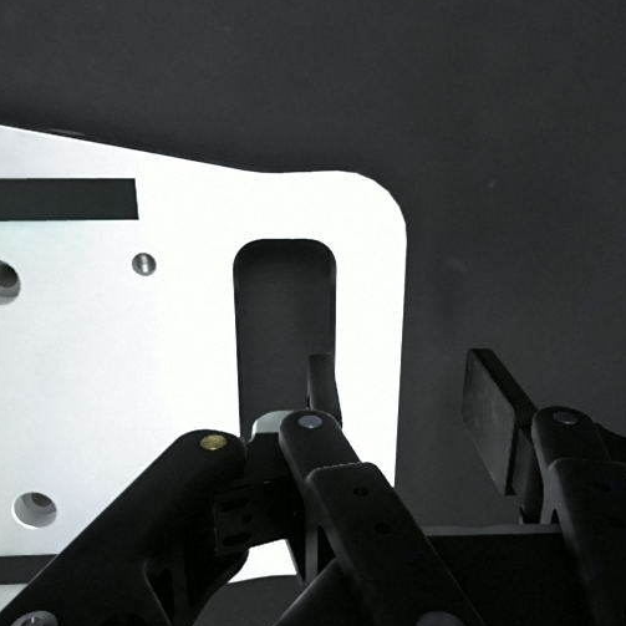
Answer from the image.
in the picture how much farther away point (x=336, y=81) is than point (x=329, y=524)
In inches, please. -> 3.2 in
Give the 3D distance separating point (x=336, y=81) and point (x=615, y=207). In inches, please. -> 3.6 in
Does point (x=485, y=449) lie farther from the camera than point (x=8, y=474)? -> No
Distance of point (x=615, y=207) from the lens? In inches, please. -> 7.5 in
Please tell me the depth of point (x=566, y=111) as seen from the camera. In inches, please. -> 7.1 in
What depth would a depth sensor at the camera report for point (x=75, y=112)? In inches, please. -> 6.8 in
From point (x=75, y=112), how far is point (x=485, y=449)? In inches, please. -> 5.5 in
